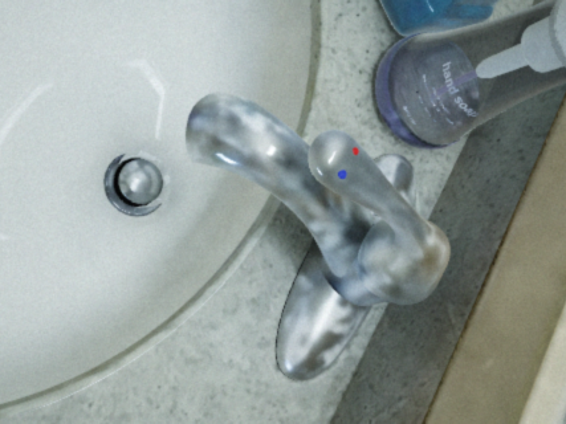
Kindly provide the distance between the faucet handle at 411,260 and the clear pump bottle at 503,73. Answer in centimetres. A rough figure will do. Return JSON. -> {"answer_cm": 12}
Camera-to-drain stopper at 138,187 range? Answer in centimetres. A rough figure will do. Return JSON. -> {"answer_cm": 47}
Work out whether the clear pump bottle at 503,73 or the faucet handle at 411,260 is the more distant one. Return JSON. -> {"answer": "clear pump bottle"}
Estimate the true distance between the drain stopper at 138,187 and the spot at pixel 96,285. Answer in centimetres. A rough figure will do. Return JSON. -> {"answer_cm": 8}
What is the depth value of the spot at pixel 88,178? Answer in centimetres. A rough figure will do. Return JSON. -> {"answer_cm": 46}
Judging from the image, how far is the spot at pixel 484,317 from the spot at pixel 40,37? Answer in centimetres. A rough figure will do. Return JSON. -> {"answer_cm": 36}
